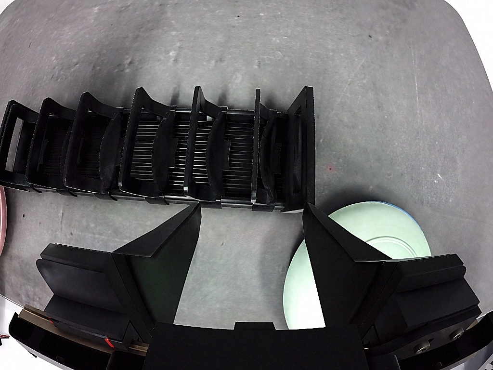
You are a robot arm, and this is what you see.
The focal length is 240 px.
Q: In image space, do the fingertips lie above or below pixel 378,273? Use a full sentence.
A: In the 2D image, the fingertips are above pixel 378,273.
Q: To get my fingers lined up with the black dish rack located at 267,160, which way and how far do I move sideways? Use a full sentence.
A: Taken left-right from the claw, the black dish rack located at 267,160 is located 1.7 centimetres right.
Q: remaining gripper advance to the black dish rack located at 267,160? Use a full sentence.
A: Along the tool axis, the black dish rack located at 267,160 sits beyond the tool tip by 13.6 centimetres.
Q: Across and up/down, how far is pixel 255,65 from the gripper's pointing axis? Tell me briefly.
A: Go 0.4 centimetres right and 7.5 centimetres up.
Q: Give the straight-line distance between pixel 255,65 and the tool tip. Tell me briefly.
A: Measured from the fingertips, pixel 255,65 is 24.9 centimetres away.
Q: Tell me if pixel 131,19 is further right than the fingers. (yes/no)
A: no
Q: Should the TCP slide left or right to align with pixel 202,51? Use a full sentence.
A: Relative to the end effector, pixel 202,51 falls on the left.
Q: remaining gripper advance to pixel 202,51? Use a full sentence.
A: Looking down the gripper's axis, the fingertips are behind pixel 202,51 by 25.0 centimetres.
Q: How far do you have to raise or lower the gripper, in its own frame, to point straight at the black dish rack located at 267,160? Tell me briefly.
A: Shift 2.6 centimetres down.
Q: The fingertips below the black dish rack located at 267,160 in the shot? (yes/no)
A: Yes.
